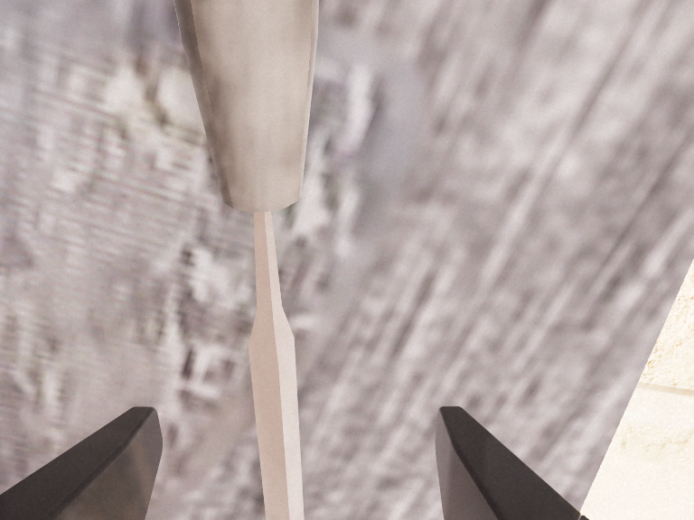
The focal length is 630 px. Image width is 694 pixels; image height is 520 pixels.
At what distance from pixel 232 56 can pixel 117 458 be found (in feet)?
0.201

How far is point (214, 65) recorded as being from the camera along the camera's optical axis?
3.04 inches

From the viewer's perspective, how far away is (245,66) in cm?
7.7

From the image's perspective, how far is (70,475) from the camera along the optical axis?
0.088m

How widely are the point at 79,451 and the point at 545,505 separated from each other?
0.067 metres

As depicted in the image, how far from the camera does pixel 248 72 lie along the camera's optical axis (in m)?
0.077

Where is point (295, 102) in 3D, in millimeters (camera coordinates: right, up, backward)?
(-7, 21, -83)

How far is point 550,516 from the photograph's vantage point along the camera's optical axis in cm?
7.8

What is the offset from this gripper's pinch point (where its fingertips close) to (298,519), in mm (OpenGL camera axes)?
(-1, -26, -20)

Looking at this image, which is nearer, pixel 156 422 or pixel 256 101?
pixel 256 101

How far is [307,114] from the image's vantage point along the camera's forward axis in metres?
0.087

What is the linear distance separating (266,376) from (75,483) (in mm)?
35

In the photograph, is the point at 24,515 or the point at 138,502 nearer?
the point at 24,515

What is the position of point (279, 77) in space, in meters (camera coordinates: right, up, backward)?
(-0.008, 0.023, -0.079)

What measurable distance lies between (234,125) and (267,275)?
0.090 ft

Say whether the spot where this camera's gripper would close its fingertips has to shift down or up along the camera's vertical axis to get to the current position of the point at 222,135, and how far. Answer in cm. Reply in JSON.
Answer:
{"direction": "up", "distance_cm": 4.6}

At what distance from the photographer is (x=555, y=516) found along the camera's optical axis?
78mm

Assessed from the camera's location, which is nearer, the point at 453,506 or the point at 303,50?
the point at 303,50

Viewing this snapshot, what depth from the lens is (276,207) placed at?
0.296ft

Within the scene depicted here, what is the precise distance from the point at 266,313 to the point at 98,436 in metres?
0.033

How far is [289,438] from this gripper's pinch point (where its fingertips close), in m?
0.007

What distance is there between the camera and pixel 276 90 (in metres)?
0.080

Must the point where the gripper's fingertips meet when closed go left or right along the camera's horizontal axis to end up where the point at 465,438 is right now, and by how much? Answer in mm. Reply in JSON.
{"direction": "right", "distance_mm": 28}

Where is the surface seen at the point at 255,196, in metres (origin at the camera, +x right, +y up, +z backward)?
(-0.013, 0.009, -0.088)
